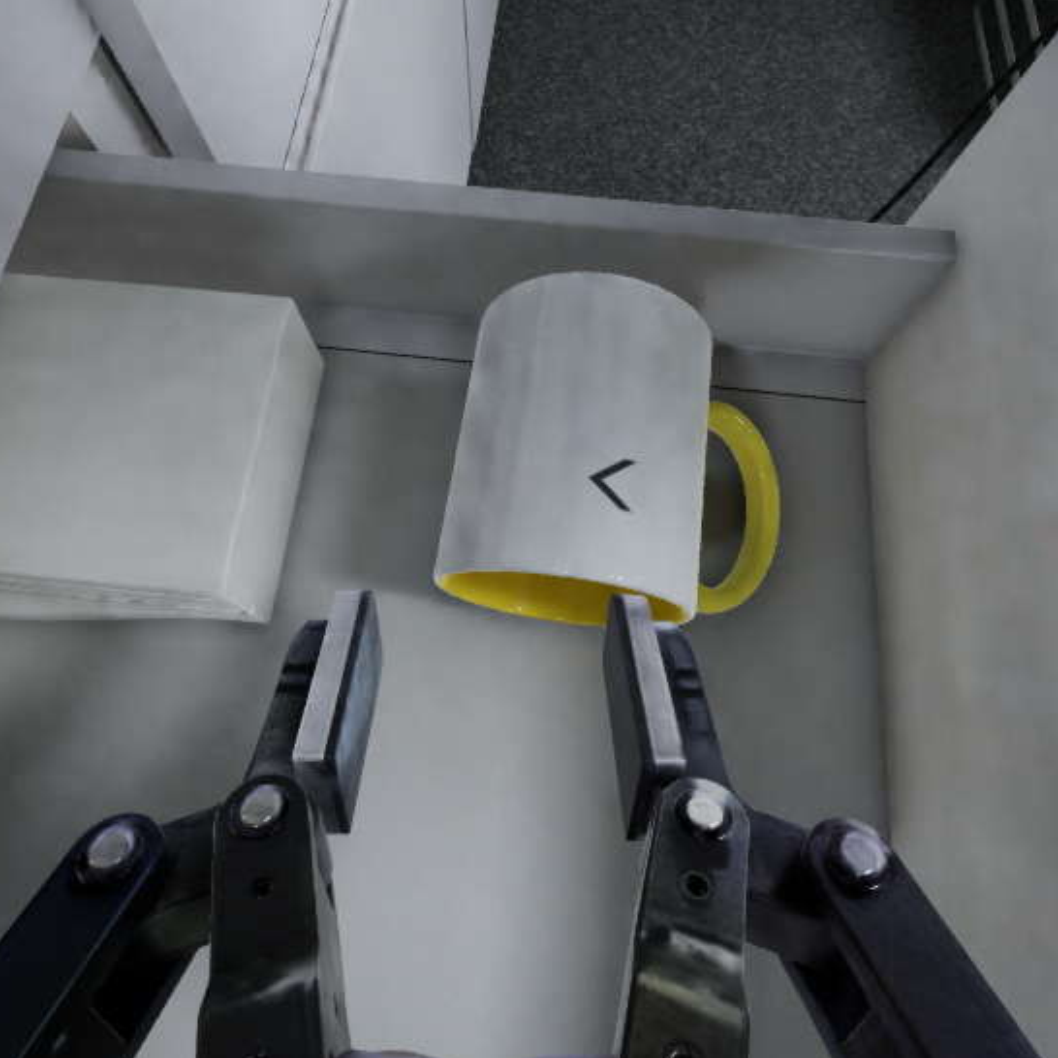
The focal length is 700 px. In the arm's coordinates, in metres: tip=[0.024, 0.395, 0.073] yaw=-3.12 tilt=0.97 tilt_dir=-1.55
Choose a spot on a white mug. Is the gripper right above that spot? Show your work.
White mug: pixel (582, 390)
Spot straight below the gripper: (497, 666)
Error right in the image ~ 0.026 m
Error up in the image ~ 0.070 m
Image right, in the arm's axes = (cos(yaw), sin(yaw)) = (cos(-3.12), sin(-3.12)) = (-1.000, -0.022)
Image up, in the arm's axes = (-sin(yaw), cos(yaw)) = (0.022, -1.000)
Move = error right * image right + error up * image up = 0.026 * (-1.000, -0.022) + 0.070 * (0.022, -1.000) = (-0.024, -0.071) m
Goal = tip + move = (0.024, 0.395) + (-0.024, -0.071) = (0.000, 0.324) m
Distance to move = sqrt((-0.024)**2 + (-0.071)**2) = 0.075 m
Lined up (within 0.02 m)? 0.075 >= 0.02, so no
